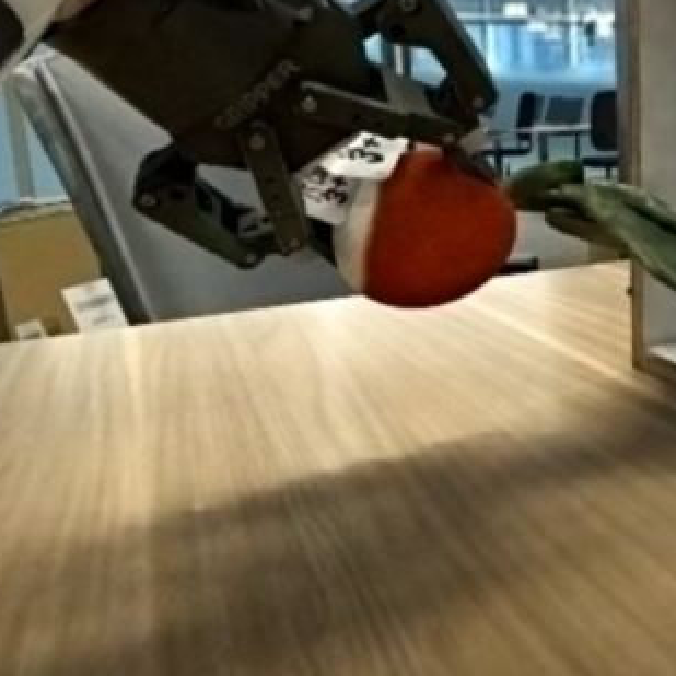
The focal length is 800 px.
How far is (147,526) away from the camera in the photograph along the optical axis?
0.351 meters

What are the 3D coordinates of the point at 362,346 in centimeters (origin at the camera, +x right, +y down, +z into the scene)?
(1.9, 0.4, 57.6)

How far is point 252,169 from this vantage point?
0.302 meters

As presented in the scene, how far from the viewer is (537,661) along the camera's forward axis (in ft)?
0.778

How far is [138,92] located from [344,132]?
76 millimetres

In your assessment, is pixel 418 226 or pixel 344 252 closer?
pixel 418 226

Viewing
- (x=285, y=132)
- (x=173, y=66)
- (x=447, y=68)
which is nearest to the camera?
(x=173, y=66)

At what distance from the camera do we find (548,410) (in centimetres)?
42.2

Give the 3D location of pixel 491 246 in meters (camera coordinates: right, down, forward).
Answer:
(0.063, -0.038, 0.321)

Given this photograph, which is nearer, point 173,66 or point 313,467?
point 173,66

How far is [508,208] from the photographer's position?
1.085 feet

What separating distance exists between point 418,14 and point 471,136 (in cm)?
6.2

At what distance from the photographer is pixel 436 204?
313mm

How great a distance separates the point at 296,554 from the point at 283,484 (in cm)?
6.2

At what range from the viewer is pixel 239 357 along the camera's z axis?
0.579 metres

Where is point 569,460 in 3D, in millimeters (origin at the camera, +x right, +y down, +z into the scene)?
(107, 55, 361)

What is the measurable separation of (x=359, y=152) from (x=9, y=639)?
213 millimetres

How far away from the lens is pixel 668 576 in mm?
266

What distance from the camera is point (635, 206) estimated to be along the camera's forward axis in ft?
1.118

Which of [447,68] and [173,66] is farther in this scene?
[447,68]

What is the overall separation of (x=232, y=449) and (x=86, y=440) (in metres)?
0.085

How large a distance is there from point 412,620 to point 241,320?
0.447 meters

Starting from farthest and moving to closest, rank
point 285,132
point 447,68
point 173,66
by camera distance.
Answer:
point 285,132, point 447,68, point 173,66
